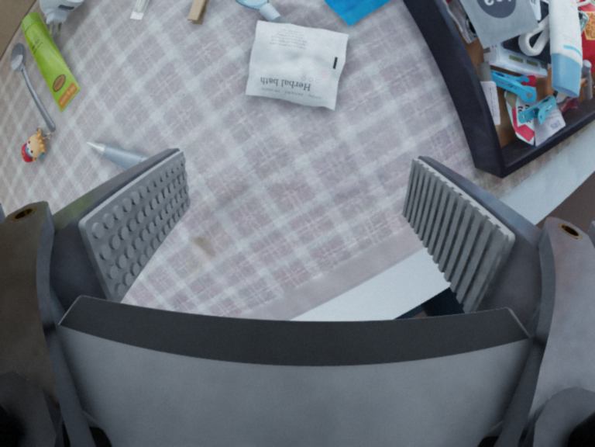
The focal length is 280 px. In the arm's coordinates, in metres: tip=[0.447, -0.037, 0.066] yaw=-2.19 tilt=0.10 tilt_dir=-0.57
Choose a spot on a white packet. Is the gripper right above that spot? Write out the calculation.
White packet: at (318, 64)
Spot straight below the gripper: (299, 138)
Error right in the image ≈ 0.014 m
Error up in the image ≈ 0.065 m
Image right, in the arm's axes = (cos(yaw), sin(yaw)) = (cos(-2.19), sin(-2.19)) = (-0.580, -0.814)
Image up, in the arm's axes = (-sin(yaw), cos(yaw)) = (0.814, -0.580)
Move = error right × image right + error up × image up = 0.014 × (-0.580, -0.814) + 0.065 × (0.814, -0.580) = (0.045, -0.049) m
New position = tip + move = (0.447, -0.037) + (0.045, -0.049) = (0.492, -0.086) m
Distance to move = √(0.045² + (-0.049)²) = 0.067 m
Lined up (within 0.02 m)? 0.067 ≥ 0.02, so no
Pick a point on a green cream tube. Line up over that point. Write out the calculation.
Green cream tube: at (64, 86)
Spot straight below the gripper: (299, 138)
Error right in the image ≈ -0.271 m
Error up in the image ≈ 0.078 m
Image right, in the arm's axes = (cos(yaw), sin(yaw)) = (cos(-2.19), sin(-2.19)) = (-0.580, -0.814)
Image up, in the arm's axes = (-sin(yaw), cos(yaw)) = (0.814, -0.580)
Move = error right × image right + error up × image up = -0.271 × (-0.580, -0.814) + 0.078 × (0.814, -0.580) = (0.221, 0.175) m
New position = tip + move = (0.447, -0.037) + (0.221, 0.175) = (0.668, 0.138) m
Distance to move = √(0.221² + 0.175²) = 0.282 m
Lined up before moving (within 0.02 m)? 0.282 ≥ 0.02, so no
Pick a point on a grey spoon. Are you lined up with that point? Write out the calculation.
Grey spoon: at (40, 105)
Spot straight below the gripper: (299, 138)
Error right in the image ≈ -0.320 m
Error up in the image ≈ 0.064 m
Image right, in the arm's axes = (cos(yaw), sin(yaw)) = (cos(-2.19), sin(-2.19)) = (-0.580, -0.814)
Image up, in the arm's axes = (-sin(yaw), cos(yaw)) = (0.814, -0.580)
Move = error right × image right + error up × image up = -0.320 × (-0.580, -0.814) + 0.064 × (0.814, -0.580) = (0.238, 0.223) m
New position = tip + move = (0.447, -0.037) + (0.238, 0.223) = (0.685, 0.186) m
Distance to move = √(0.238² + 0.223²) = 0.326 m
Lined up (within 0.02 m)? 0.326 ≥ 0.02, so no
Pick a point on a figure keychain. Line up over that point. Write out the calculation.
Figure keychain: at (30, 154)
Spot straight below the gripper: (299, 138)
Error right in the image ≈ -0.331 m
Error up in the image ≈ 0.006 m (measured parallel to the ground, though from here the point appears below the landing spot)
Image right, in the arm's axes = (cos(yaw), sin(yaw)) = (cos(-2.19), sin(-2.19)) = (-0.580, -0.814)
Image up, in the arm's axes = (-sin(yaw), cos(yaw)) = (0.814, -0.580)
Move = error right × image right + error up × image up = -0.331 × (-0.580, -0.814) + 0.006 × (0.814, -0.580) = (0.197, 0.266) m
New position = tip + move = (0.447, -0.037) + (0.197, 0.266) = (0.644, 0.229) m
Distance to move = √(0.197² + 0.266²) = 0.331 m
Lined up before moving (within 0.02 m)? 0.331 ≥ 0.02, so no
